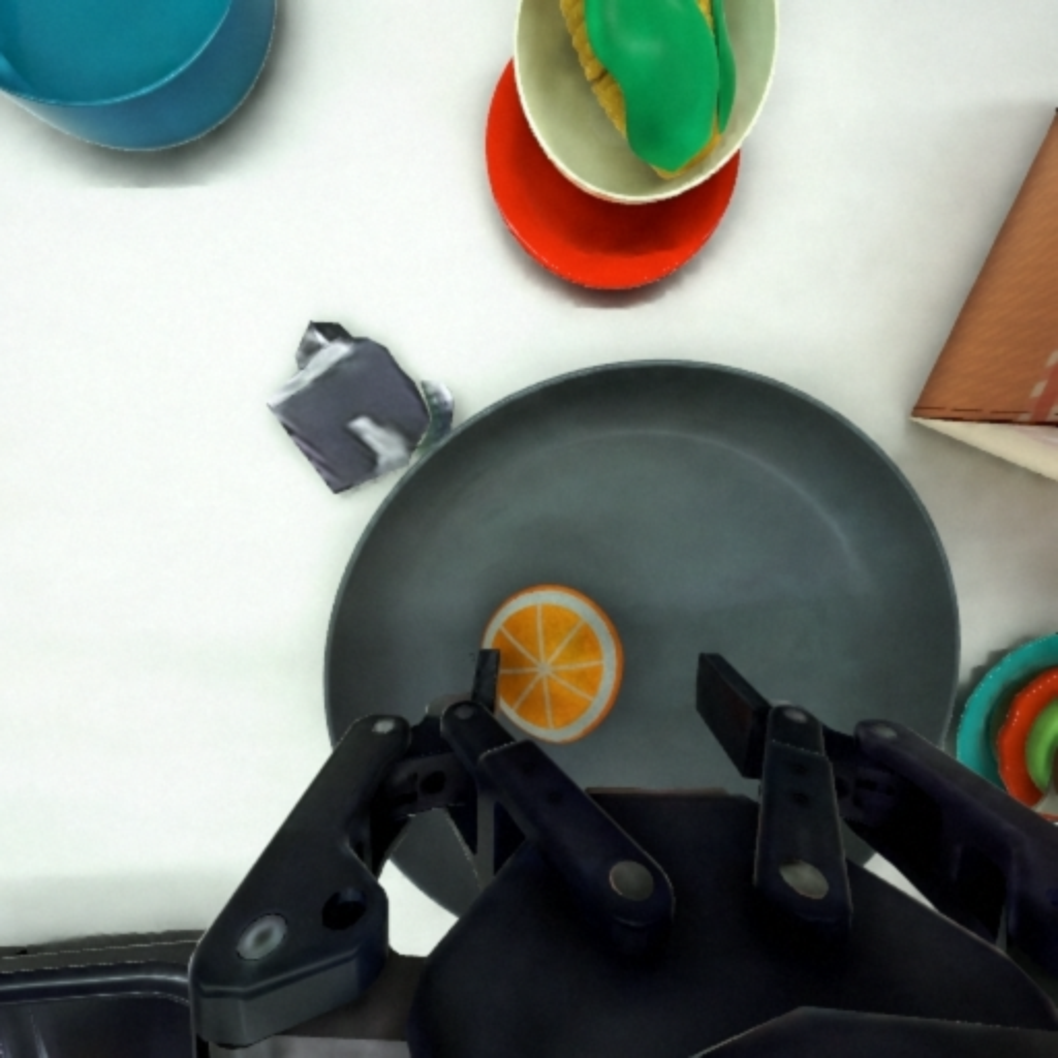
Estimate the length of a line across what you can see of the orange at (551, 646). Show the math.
True span ≈ 5.8 cm
Edges: (533, 586), (579, 737)
Span in pixels = sqrt((579 - 533)^2 + (737 - 586)^2) = 158 px
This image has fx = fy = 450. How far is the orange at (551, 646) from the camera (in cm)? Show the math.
Distance from the camera = focal length * true span / span in pixels = 450 * 5.8 / 158 = 16.5 cm
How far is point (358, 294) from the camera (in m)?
0.18
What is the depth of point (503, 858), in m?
0.09
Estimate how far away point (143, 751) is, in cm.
21.0
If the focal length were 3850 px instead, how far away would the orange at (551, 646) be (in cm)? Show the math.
Distance from the camera = focal length * true span / span in pixels = 3850 * 5.8 / 158 = 141.3 cm
